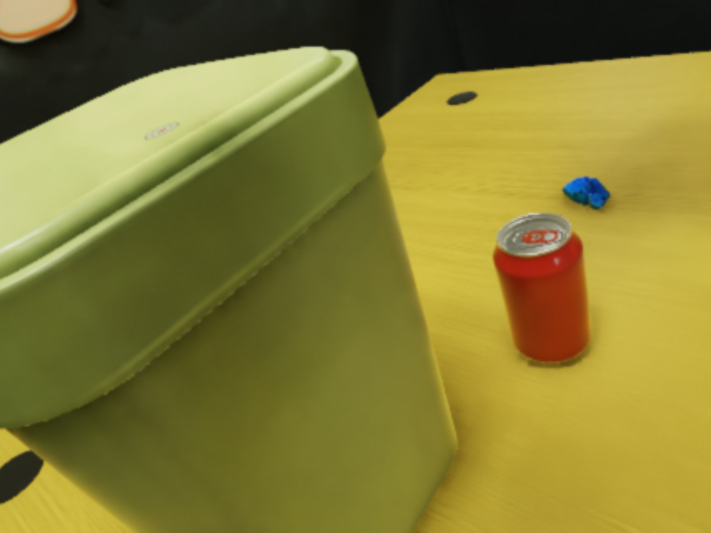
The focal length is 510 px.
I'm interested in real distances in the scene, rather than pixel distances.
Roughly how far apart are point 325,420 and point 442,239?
1.312 feet

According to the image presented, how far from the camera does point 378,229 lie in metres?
0.257

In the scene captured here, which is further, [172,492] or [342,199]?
[342,199]

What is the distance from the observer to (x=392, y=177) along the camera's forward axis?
0.798 meters

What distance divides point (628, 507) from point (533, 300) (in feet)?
0.471

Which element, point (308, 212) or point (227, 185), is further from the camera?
point (308, 212)

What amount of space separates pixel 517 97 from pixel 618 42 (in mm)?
577

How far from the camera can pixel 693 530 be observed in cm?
29.2

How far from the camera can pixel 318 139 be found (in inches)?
8.32

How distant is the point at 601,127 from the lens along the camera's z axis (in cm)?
71.5

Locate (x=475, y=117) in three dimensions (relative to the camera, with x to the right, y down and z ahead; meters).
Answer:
(0.209, -0.259, 0.887)

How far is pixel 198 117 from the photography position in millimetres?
202

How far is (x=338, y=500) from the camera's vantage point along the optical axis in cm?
27.2

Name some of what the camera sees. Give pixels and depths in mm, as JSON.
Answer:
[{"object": "blue crumpled paper", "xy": [590, 189], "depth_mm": 564}, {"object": "pop can", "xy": [538, 280], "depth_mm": 362}]

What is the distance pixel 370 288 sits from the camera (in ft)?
0.851

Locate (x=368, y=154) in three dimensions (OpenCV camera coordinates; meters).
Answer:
(0.006, -0.051, 0.236)

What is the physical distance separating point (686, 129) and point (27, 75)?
2.782 feet

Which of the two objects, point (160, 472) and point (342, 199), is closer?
point (160, 472)
